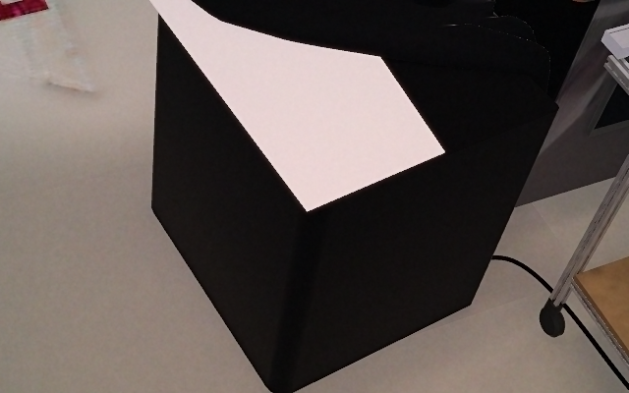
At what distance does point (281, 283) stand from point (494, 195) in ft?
1.12

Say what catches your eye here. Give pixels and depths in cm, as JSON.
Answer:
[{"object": "bin", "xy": [282, 232], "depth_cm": 131.7}]

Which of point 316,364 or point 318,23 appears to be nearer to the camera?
point 318,23

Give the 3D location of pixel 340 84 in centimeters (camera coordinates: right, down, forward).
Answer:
(3.5, -15.0, 134.6)

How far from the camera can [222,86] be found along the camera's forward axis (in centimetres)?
131.5

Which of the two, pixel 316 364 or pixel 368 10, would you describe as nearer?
pixel 368 10

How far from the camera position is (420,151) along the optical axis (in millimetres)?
1286

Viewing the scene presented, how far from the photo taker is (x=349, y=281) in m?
1.41

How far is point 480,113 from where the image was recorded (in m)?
1.35

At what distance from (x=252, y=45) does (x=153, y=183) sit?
0.44 m

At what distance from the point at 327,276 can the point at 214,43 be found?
35.2 centimetres

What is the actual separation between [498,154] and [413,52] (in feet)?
0.60

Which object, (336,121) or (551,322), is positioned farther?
(551,322)

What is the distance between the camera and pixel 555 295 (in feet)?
5.50

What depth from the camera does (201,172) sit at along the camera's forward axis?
1.50 meters

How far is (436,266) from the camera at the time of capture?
1.54m

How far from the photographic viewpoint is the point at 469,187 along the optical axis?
1398 mm

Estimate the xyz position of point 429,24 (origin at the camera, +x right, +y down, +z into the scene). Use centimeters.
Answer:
(16.2, -24.2, 141.0)
